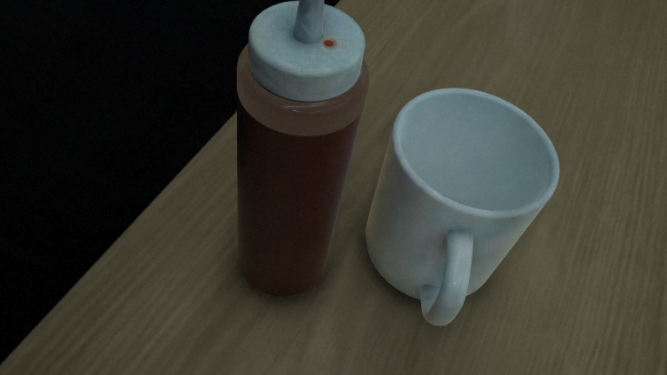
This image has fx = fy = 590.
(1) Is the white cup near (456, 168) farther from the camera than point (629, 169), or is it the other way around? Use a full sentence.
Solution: Of the white cup near (456, 168) and point (629, 169), the one with the larger depth is point (629, 169).
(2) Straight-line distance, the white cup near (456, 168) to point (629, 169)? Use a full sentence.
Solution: In the real scene, the white cup near (456, 168) and point (629, 169) are separated by 0.149 meters, point to point.
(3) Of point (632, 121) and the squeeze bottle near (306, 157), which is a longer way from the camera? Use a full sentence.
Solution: Between point (632, 121) and the squeeze bottle near (306, 157), the one lying at greater depth is point (632, 121).
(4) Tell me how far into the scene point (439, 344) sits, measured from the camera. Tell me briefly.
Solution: In camera coordinates, point (439, 344) has a depth of 0.304 meters.
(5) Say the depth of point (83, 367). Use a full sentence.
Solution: Seen from the camera, point (83, 367) lies at a depth of 0.274 meters.
